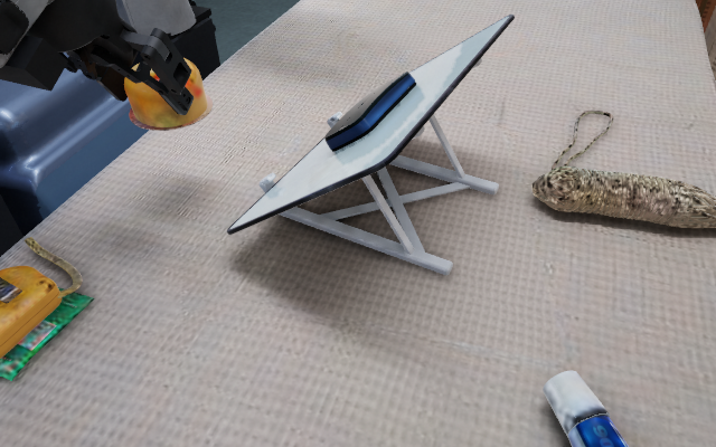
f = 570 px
the depth at the folding stand located at x=406, y=250?
0.546m.

Tell me the distance from the camera to the whiteboard located at x=342, y=167.
0.457m.

Work out how far the spot at pixel x=134, y=430 is from the camera's viewpoint.
0.424m.

Relative to the camera, is the green packet located at x=26, y=348 nearer than the spot at pixel x=521, y=110? Yes or no?
Yes.

Which has the larger distance to the camera, the spot at pixel x=290, y=249 or the orange tape measure located at x=26, y=304?
The spot at pixel x=290, y=249.

Tell me which of the spot at pixel x=10, y=8 and the spot at pixel x=618, y=199 is more distant from the lens.
The spot at pixel x=618, y=199.

How far does the camera sit from the dark rounded block located at x=369, y=111?
0.511m.

